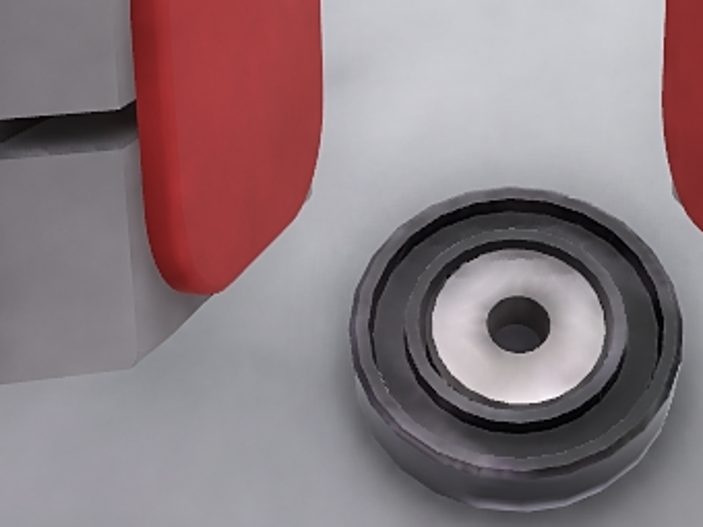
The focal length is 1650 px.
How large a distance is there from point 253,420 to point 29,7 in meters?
0.08

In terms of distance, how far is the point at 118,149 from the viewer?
4.24 inches

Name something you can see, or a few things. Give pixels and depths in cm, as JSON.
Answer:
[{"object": "open black cup", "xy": [530, 447], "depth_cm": 16.1}]

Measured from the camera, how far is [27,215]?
0.355ft

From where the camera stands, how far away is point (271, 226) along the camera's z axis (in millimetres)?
129

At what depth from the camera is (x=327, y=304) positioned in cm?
17.9

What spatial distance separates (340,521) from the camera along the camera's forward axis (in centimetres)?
16.6

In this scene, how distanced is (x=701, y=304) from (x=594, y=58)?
0.04 meters

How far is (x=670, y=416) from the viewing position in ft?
0.56

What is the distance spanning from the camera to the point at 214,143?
0.380 feet

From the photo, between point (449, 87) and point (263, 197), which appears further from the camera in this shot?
point (449, 87)

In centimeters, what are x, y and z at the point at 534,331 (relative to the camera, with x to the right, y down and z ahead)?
(1.9, 0.7, 17.4)

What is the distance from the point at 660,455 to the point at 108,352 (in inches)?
2.90

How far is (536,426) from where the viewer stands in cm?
16.1

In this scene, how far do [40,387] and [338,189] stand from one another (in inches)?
1.54

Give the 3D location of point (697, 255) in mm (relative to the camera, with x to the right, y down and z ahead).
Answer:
(38, -1, 179)
